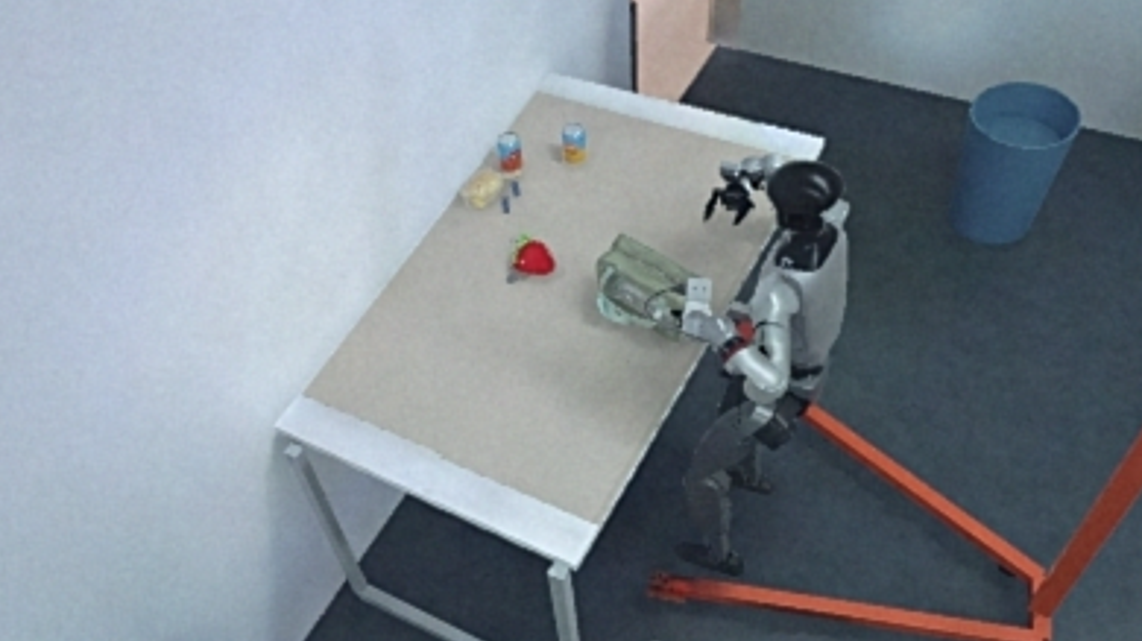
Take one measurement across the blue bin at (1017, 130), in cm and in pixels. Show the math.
Actual span ≈ 28.9 cm
Edges: (963, 139), (1050, 182)
Span in the image = √((1050 − 963)² + (182 − 139)²) = 97 px
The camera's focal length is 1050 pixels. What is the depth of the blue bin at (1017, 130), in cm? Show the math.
Depth = focal length × actual span ÷ span in the image = 1050 × 28.9 ÷ 97 = 312.8 cm
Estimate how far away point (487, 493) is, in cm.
221.0
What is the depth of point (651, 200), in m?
2.65
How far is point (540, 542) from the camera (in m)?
2.12
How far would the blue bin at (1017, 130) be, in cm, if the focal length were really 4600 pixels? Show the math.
Depth = focal length × actual span ÷ span in the image = 4600 × 28.9 ÷ 97 = 1370.5 cm
